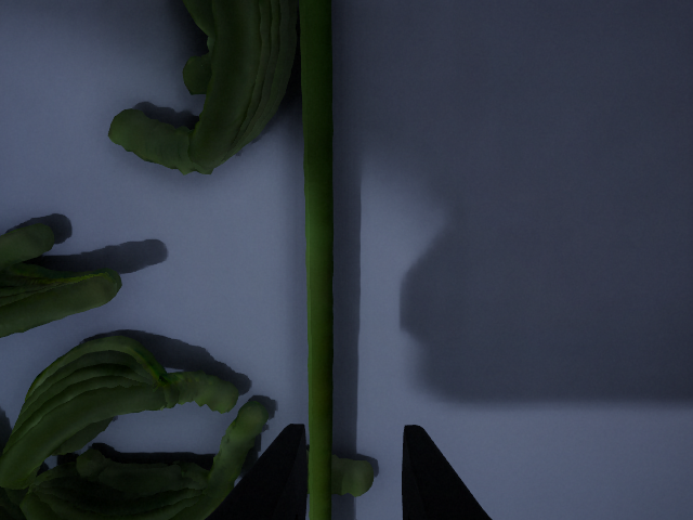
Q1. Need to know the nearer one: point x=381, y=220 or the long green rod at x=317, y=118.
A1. The long green rod at x=317, y=118

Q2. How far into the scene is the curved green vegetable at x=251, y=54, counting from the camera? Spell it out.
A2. Ten centimetres

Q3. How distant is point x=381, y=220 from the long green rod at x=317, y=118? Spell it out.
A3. Three centimetres

